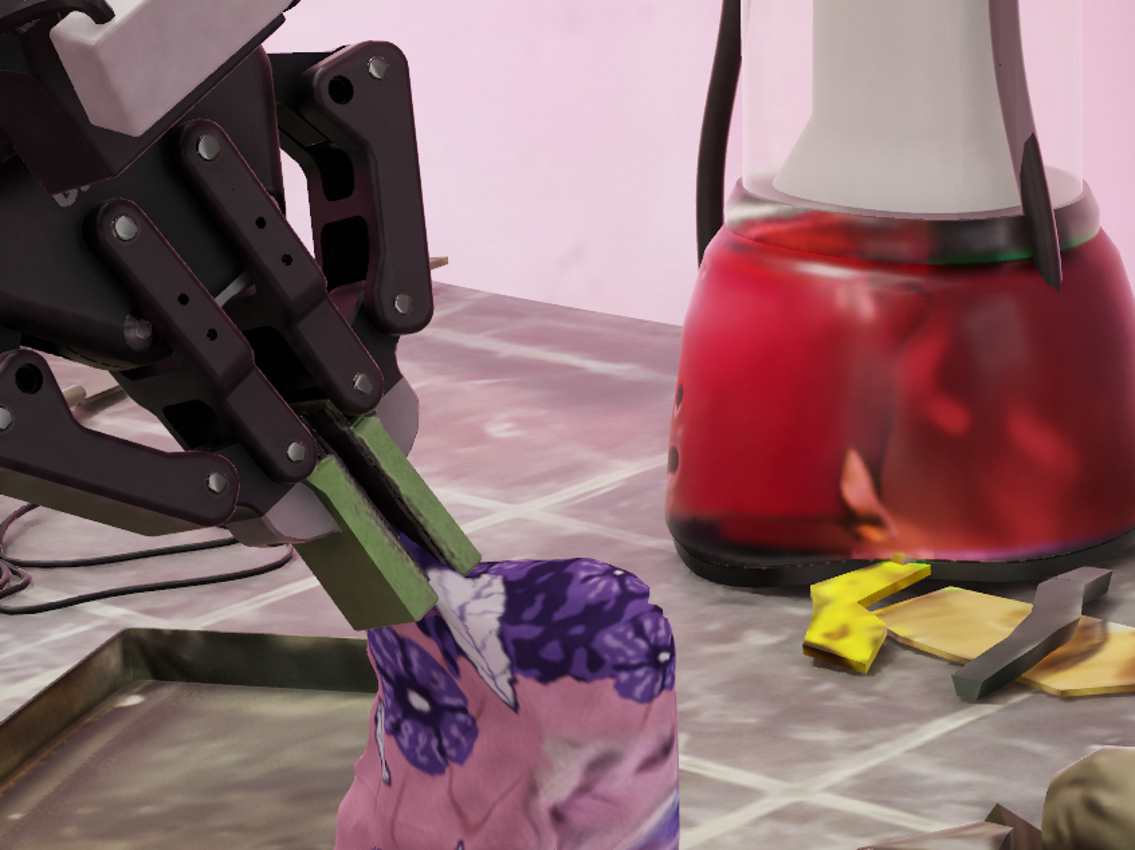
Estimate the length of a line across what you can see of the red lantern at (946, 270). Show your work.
Physical size ~ 12.6 cm
Endpoints: (697, 270), (1125, 270)
Apparent size = 1125 - 697 = 428 px
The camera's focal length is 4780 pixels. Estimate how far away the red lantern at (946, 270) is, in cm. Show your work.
Distance = focal length * physical size / apparent size = 4780 * 12.6 / 428 = 140.7 cm
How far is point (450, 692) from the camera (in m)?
0.981
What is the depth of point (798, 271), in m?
1.382
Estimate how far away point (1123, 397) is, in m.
1.399
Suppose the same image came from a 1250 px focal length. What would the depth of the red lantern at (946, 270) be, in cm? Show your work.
Distance = focal length * physical size / apparent size = 1250 * 12.6 / 428 = 36.8 cm
